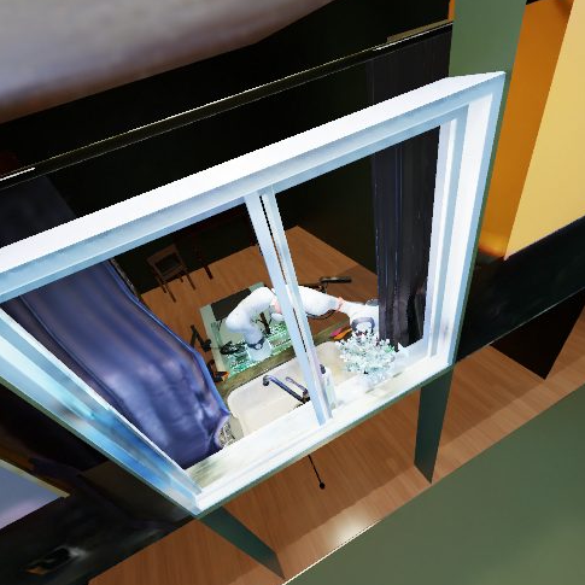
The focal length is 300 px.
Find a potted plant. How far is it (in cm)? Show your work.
Location: (368, 369)
Opposite edges: (345, 371), (389, 341)
Size in the image = √((389 − 345)² + (371 − 341)²) = 53 px
Actual size ≈ 19.4 cm
Depth = focal length × actual size ÷ size in the image = 300 × 19.4 ÷ 53 = 109.8 cm
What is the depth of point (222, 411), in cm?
107.0
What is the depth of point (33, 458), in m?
0.813
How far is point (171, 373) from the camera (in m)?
0.855
